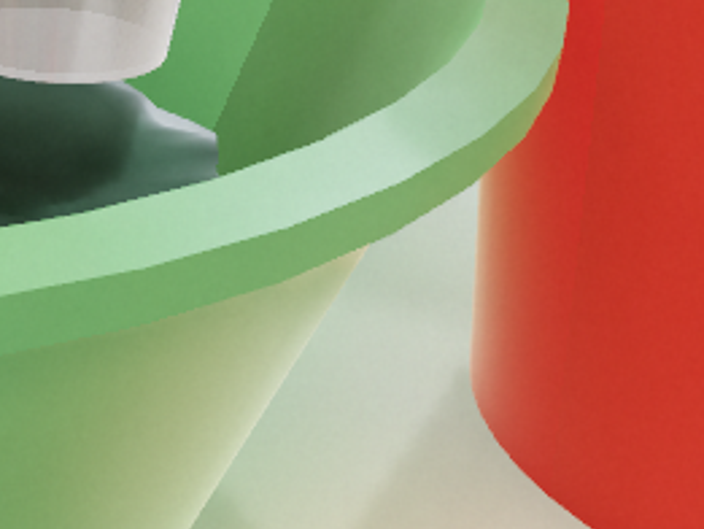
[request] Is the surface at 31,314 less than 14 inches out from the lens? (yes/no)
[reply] Yes.
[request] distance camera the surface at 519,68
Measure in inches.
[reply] 11.0 inches.
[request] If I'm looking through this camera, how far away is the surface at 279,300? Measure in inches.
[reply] 10.4 inches.
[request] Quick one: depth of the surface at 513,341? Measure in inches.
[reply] 15.4 inches.
